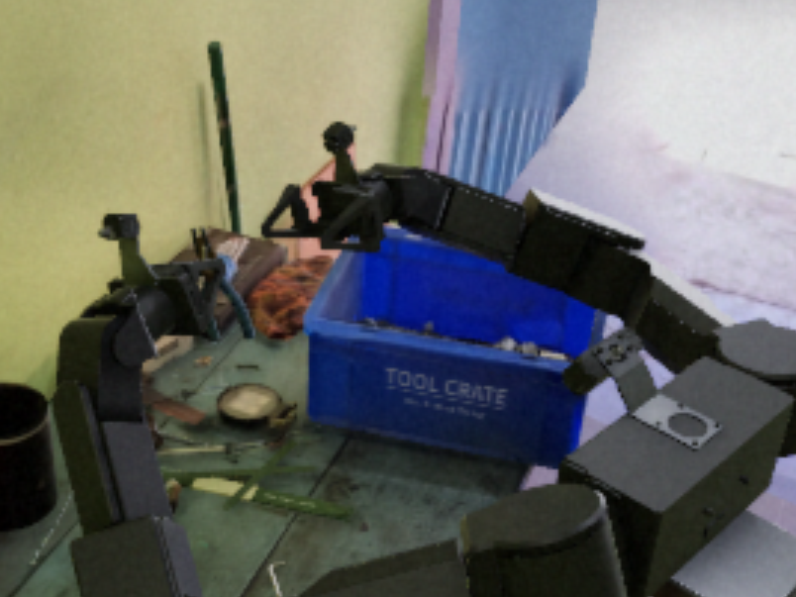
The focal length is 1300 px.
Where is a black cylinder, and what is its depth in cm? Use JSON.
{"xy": [13, 449], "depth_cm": 153.9}
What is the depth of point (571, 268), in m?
1.684
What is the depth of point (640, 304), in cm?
162.0
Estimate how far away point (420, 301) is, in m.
2.023
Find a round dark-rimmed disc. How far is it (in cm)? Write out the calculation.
Position in the image: (256, 417)
Endpoints: (216, 408), (293, 408)
Size in the image = 293 − 216 = 77 px
Actual size ≈ 10.5 cm
Depth = focal length × actual size / size in the image = 1300 × 10.5 / 77 = 177.3 cm
